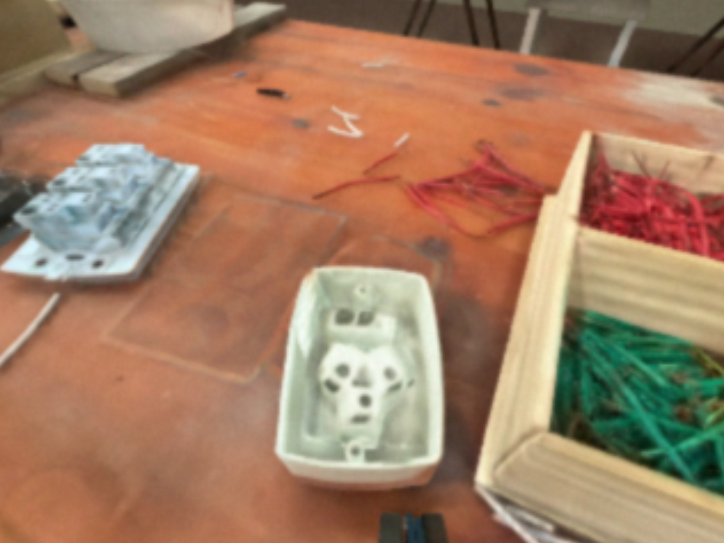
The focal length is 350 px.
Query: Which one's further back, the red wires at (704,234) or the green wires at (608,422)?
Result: The red wires is the more distant one.
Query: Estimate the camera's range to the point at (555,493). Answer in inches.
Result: It's 3.9 in away.
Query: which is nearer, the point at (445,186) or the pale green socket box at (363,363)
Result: The pale green socket box at (363,363), I think.
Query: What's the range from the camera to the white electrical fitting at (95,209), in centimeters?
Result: Looks like 21.2 cm.
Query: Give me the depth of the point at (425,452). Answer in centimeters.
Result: Around 13.0 cm.
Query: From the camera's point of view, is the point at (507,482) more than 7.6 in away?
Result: no
